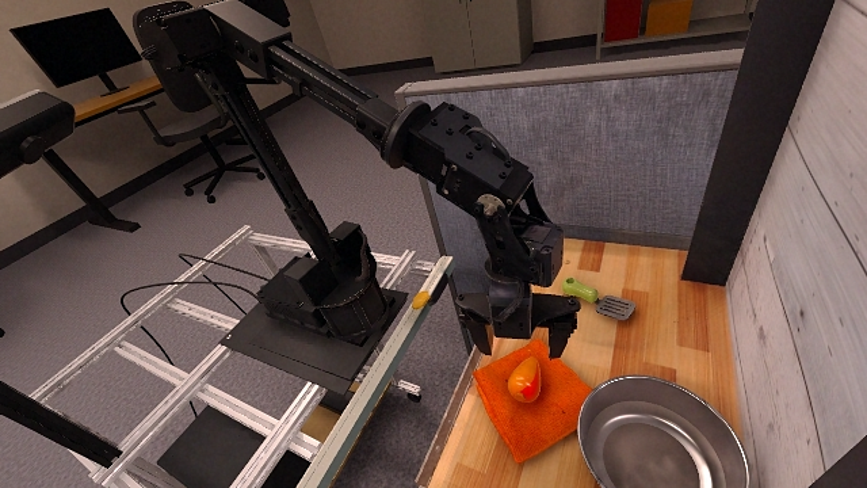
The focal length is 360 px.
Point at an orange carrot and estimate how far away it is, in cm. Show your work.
Pixel: (523, 380)
Edge pixels: (524, 360), (524, 402)
Size in pixels = 402 − 360 = 42 px
Actual size ≈ 4.3 cm
Depth = focal length × actual size / size in pixels = 360 × 4.3 / 42 = 36.9 cm
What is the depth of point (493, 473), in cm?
34.7
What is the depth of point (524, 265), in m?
0.24
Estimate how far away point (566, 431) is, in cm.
35.4
